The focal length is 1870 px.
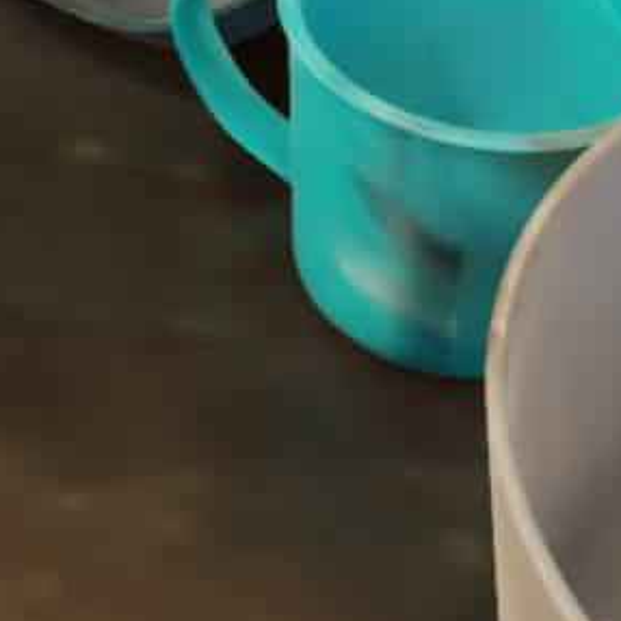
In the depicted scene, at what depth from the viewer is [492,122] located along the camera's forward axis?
0.384 m

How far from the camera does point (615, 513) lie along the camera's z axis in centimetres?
31.3

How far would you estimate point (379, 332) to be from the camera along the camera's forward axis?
341mm

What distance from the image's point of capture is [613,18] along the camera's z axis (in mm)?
351

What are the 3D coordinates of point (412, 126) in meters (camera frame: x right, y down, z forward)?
(0.016, -0.029, 0.297)

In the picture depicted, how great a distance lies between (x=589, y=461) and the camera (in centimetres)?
29.9

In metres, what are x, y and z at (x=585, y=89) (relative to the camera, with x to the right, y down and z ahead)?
(0.054, -0.044, 0.367)

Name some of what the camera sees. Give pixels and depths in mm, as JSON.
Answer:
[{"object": "teal mug", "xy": [418, 76], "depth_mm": 375}]

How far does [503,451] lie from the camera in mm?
221

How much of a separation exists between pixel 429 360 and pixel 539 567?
0.133 metres

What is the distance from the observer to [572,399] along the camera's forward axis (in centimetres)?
28.2

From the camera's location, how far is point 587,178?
0.255 meters
